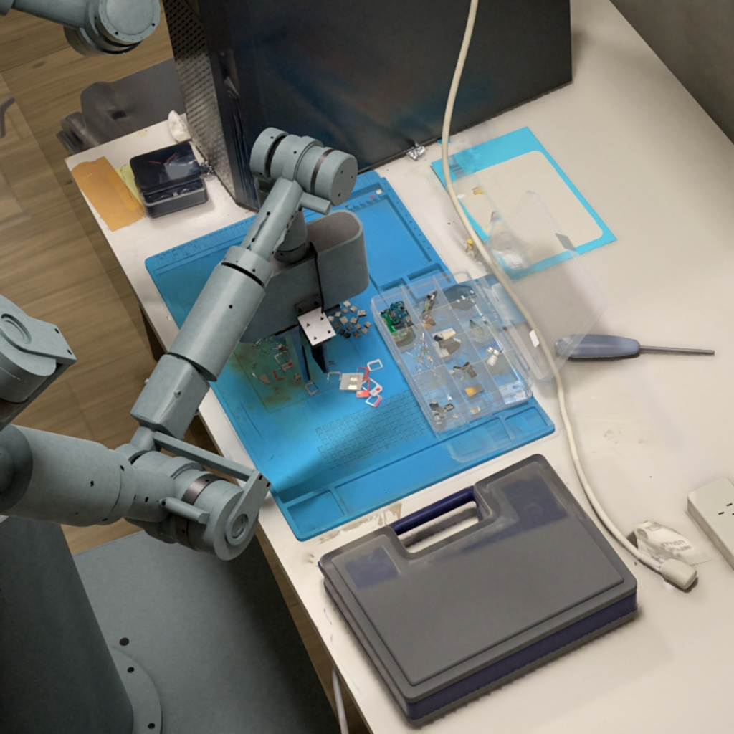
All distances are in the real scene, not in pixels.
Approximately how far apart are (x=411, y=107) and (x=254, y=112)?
0.208 m

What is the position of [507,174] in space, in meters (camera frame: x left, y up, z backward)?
(-0.164, 0.224, -2.562)

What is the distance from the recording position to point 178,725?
2642mm

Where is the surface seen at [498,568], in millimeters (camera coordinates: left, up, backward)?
(-127, -195, -2131)

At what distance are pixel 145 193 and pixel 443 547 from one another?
65.9cm

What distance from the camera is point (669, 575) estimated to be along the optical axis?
2.158 metres

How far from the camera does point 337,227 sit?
2.229 m

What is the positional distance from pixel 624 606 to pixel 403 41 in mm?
723

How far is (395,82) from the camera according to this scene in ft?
8.240

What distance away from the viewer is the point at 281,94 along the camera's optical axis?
96.05 inches

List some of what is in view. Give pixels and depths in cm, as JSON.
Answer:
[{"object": "clear box lid", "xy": [515, 257], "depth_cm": 238.2}, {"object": "white cable", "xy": [680, 575], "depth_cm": 215.1}, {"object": "black case", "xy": [148, 175], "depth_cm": 258.0}]

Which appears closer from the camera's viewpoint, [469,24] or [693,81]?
[469,24]

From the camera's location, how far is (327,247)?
2.212 metres

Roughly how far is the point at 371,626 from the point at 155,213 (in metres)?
0.679

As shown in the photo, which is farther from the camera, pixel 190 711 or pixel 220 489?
pixel 190 711

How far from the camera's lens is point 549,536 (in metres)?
2.150

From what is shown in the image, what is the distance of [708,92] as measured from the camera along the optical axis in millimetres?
2622

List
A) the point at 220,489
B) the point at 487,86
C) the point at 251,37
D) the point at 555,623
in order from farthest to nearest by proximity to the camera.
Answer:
the point at 487,86, the point at 251,37, the point at 555,623, the point at 220,489
